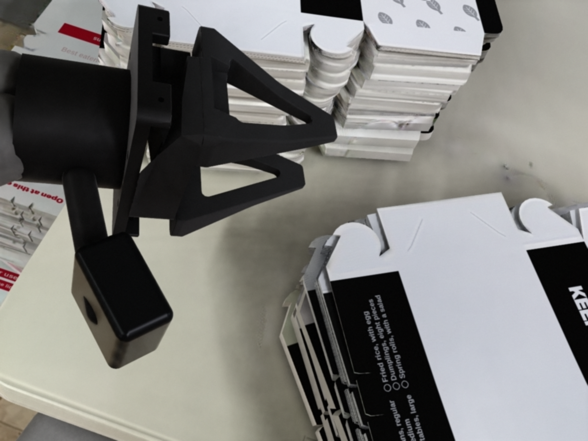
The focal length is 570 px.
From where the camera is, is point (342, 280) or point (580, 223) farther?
point (580, 223)

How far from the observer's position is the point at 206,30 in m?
0.263

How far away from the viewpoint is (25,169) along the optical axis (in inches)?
9.67

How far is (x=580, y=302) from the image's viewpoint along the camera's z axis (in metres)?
0.415

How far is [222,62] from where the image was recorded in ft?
0.853

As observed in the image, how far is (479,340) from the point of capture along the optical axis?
1.278 ft

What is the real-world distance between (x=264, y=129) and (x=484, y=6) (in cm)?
32.8

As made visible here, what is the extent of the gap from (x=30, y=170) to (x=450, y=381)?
279mm

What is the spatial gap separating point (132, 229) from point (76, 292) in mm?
69

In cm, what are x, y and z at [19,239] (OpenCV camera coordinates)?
(-48.9, 3.3, 102.5)

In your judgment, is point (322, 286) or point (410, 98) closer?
point (322, 286)

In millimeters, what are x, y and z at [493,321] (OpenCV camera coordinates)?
(138, 70, 398)

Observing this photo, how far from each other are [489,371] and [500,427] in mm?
36

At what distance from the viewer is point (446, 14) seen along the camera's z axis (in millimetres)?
483

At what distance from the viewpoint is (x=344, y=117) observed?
533mm

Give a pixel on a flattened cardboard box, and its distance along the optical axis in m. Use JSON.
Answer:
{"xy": [311, 273], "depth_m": 0.434}

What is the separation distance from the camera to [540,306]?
1.340 ft
